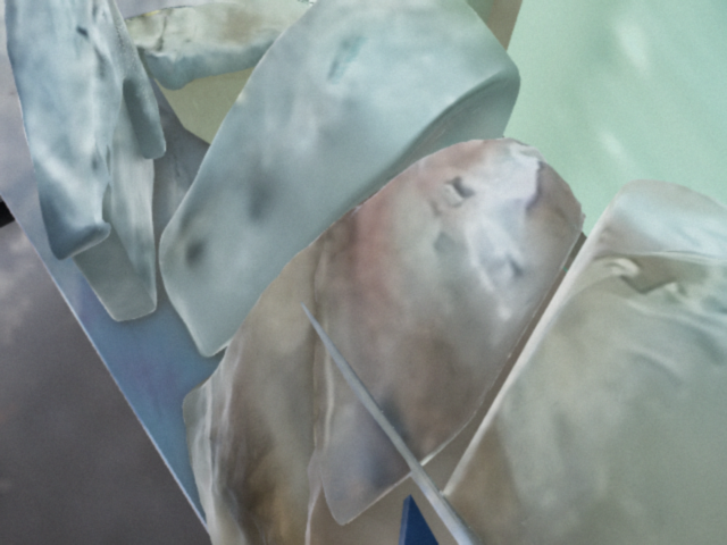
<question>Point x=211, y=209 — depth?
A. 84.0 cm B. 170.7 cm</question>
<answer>A.</answer>
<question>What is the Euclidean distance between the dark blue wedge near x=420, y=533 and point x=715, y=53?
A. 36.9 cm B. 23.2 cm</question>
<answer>A.</answer>
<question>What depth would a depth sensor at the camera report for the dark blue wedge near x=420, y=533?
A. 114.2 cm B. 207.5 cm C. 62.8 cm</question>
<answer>C.</answer>
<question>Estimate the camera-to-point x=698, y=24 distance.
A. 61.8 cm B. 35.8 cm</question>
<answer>A.</answer>
